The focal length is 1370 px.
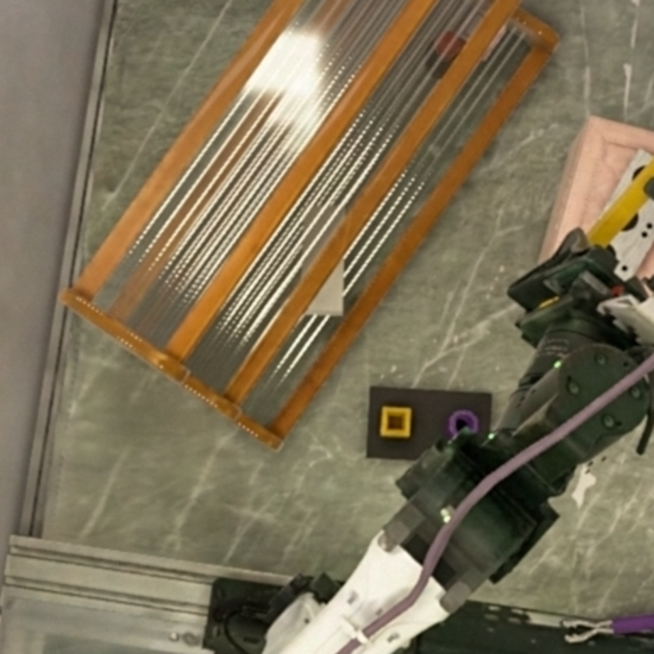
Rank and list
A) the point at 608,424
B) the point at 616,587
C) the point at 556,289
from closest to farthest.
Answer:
the point at 608,424 → the point at 556,289 → the point at 616,587

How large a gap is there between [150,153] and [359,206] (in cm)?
27.9

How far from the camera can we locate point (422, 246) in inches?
53.72

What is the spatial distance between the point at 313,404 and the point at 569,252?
0.434 meters

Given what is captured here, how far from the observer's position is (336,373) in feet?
4.425

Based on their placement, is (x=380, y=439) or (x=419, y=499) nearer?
(x=419, y=499)

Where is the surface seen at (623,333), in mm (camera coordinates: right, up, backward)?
(190, -4, -895)

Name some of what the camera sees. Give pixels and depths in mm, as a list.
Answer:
- shelf rack [326,125]: 1076 mm

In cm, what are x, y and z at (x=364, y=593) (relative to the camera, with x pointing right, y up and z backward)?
(2.3, -16.3, -84.2)

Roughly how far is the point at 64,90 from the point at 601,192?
0.515 m

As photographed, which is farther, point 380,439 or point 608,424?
point 380,439

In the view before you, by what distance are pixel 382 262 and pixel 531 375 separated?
486mm

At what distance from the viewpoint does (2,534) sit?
129.7cm

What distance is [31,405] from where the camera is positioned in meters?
1.346

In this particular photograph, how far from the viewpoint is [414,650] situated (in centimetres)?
130.0

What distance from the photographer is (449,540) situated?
82.9cm

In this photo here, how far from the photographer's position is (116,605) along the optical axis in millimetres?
1320

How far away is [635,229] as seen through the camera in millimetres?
1243
